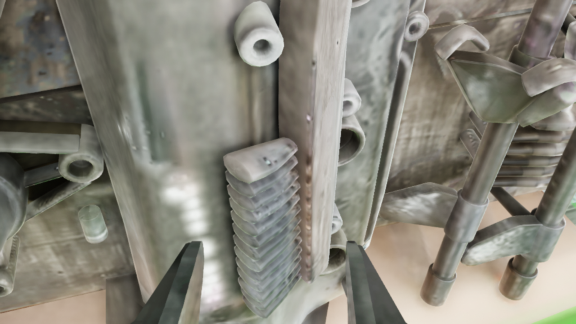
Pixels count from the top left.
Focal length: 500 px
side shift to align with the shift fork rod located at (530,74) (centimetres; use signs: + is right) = 9.7
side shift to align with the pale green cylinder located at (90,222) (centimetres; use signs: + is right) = -9.7
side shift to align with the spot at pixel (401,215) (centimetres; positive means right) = 7.4
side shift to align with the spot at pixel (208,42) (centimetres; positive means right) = -2.0
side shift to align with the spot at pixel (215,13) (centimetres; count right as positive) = -1.8
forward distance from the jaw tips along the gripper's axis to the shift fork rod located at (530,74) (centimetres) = 8.7
